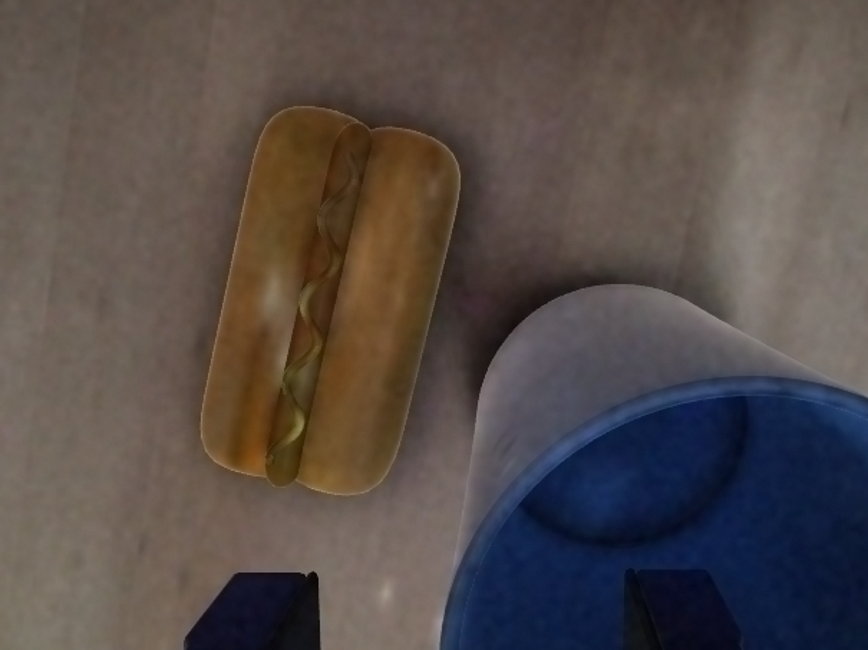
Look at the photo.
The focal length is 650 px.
### You're looking through the wrist camera. How would you move to aim straight at the hot dog toy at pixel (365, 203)?
Left by 2.8 cm, up by 6.0 cm.

### Gripper needs to go left or right to reach pixel (253, 214)?
Left.

### Distance of the hot dog toy from the lens?
15.2 cm.

### How does the arm need to move the fingertips, in the gripper frame, to reach pixel (291, 175)?
Left by 4.5 cm, up by 6.6 cm, forward by 6.4 cm.

